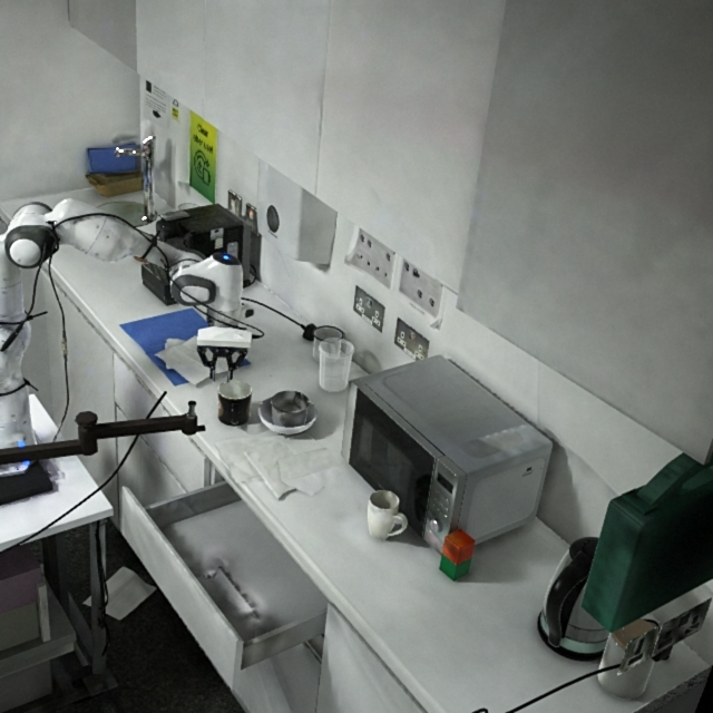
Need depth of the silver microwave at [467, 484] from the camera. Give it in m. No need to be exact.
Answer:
2.3 metres
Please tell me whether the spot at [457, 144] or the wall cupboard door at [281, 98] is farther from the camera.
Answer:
the wall cupboard door at [281, 98]
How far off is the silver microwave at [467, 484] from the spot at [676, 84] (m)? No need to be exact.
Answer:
1.0 metres
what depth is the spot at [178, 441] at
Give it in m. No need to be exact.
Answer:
2.9 metres
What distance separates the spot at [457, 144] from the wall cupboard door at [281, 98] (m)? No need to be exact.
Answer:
0.7 metres
